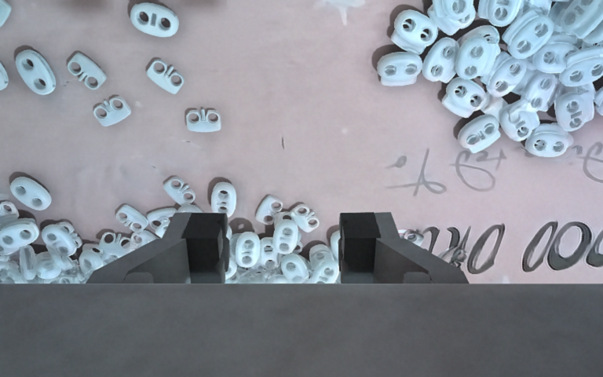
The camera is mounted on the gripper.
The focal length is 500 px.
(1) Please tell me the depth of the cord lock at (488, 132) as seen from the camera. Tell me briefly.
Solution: Its depth is about 265 millimeters.
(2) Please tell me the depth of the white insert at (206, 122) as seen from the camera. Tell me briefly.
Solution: Its depth is about 262 millimeters.
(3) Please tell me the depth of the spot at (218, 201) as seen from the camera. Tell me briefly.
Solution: Its depth is about 285 millimeters.
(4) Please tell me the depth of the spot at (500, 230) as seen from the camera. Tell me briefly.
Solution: Its depth is about 302 millimeters.
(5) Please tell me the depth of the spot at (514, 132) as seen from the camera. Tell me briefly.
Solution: Its depth is about 264 millimeters.
